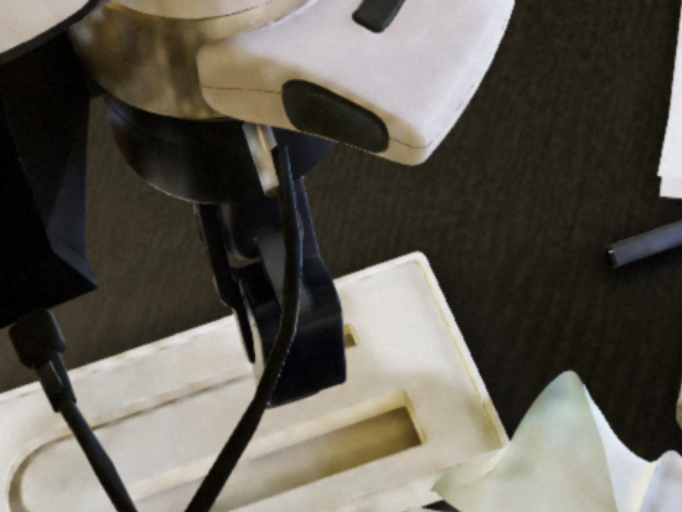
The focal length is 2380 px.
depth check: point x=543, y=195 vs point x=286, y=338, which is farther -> point x=543, y=195
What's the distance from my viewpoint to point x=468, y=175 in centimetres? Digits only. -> 92.8
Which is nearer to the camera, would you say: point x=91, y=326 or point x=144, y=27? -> point x=144, y=27
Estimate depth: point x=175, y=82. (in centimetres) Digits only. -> 66.8
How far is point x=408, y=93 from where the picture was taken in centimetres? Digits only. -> 65.4
